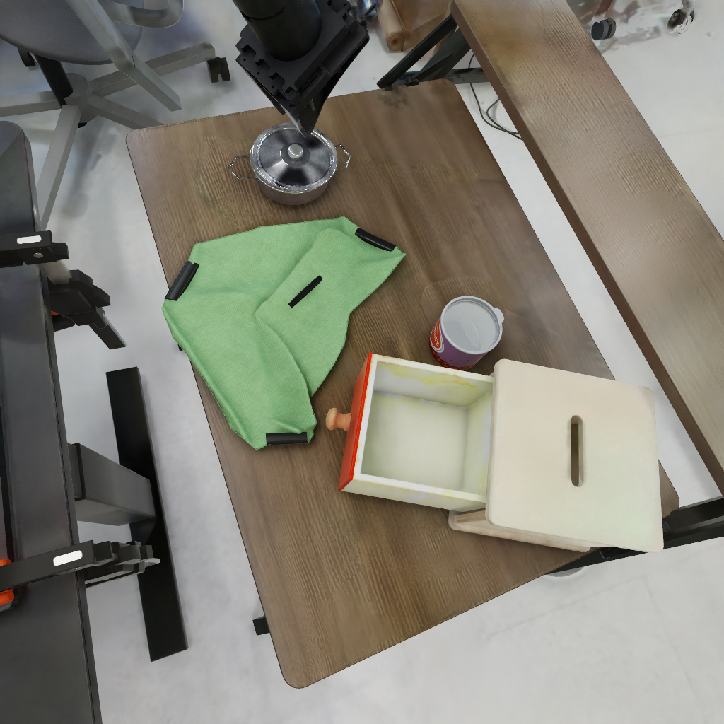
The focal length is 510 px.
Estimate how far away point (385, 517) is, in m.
0.50
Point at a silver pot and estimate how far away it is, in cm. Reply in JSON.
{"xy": [261, 183], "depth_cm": 58.8}
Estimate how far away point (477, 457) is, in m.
0.47
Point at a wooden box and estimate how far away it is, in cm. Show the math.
Position in the image: (591, 484)
Edges: (326, 417), (658, 475)
Apparent size = sqrt((658 - 326)^2 + (475 - 417)^2) = 337 px
Actual size ≈ 29.2 cm
Depth = focal length * actual size / apparent size = 510 * 29.2 / 337 = 44.2 cm
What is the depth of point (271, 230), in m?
0.58
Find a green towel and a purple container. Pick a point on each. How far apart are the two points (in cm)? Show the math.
Green towel: at (240, 312), depth ≈ 54.0 cm
Purple container: at (450, 355), depth ≈ 53.7 cm
Difference across the image ≈ 22.7 cm
Depth difference = 54.0 - 53.7 = 0.3 cm
Total distance = sqrt(difference across the image^2 + depth difference^2) = sqrt(22.7^2 + 0.3^2) = 22.7 cm
